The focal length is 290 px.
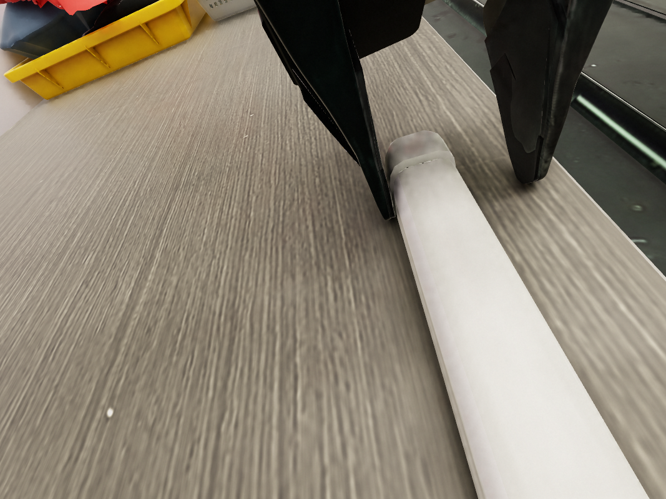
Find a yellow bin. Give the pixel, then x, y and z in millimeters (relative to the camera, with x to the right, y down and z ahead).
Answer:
(68, 60), at (-495, -352, 528)

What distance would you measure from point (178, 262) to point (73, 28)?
2.198 feet

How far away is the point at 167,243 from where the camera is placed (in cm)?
18.5

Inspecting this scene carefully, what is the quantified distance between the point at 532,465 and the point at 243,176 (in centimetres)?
20.4

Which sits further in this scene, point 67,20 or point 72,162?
point 67,20

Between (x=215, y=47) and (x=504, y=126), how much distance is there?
1.550 ft

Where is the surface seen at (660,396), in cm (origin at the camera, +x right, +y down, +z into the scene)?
(8.9, 4.0, 8.5)

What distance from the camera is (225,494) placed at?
9.6 cm

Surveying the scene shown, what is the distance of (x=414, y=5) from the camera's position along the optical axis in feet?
0.399

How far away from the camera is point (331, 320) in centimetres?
12.3

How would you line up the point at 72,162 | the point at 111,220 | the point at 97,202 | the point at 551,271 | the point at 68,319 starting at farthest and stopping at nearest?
the point at 72,162 → the point at 97,202 → the point at 111,220 → the point at 68,319 → the point at 551,271

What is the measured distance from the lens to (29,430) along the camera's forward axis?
0.130 metres

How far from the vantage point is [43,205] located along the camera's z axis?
0.905 ft

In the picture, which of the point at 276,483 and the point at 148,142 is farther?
the point at 148,142

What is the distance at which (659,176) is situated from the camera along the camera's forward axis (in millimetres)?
135

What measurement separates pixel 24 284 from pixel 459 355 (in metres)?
0.285

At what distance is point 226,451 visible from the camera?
0.104 metres

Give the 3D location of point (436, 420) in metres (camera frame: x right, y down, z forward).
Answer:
(0.032, 0.054, 0.094)
